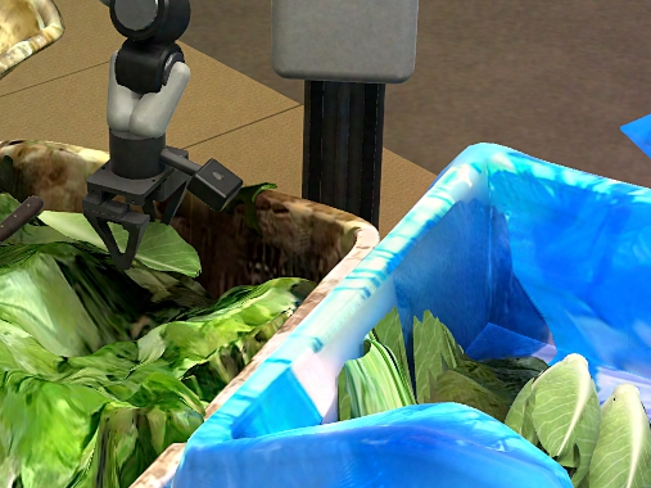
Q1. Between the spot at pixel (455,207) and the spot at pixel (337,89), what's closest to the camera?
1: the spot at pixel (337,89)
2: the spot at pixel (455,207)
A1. 2

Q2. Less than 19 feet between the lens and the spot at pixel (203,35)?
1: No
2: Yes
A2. 2

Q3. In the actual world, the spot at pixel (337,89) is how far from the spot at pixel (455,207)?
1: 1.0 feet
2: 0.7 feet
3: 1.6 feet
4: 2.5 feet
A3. 3

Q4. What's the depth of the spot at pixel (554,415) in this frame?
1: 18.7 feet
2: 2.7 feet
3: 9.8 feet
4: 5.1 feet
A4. 4

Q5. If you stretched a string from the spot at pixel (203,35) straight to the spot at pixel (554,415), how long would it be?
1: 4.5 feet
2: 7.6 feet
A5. 2

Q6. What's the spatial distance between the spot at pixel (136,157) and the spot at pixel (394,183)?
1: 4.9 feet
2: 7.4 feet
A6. 1

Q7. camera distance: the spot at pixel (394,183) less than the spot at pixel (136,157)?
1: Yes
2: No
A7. 2

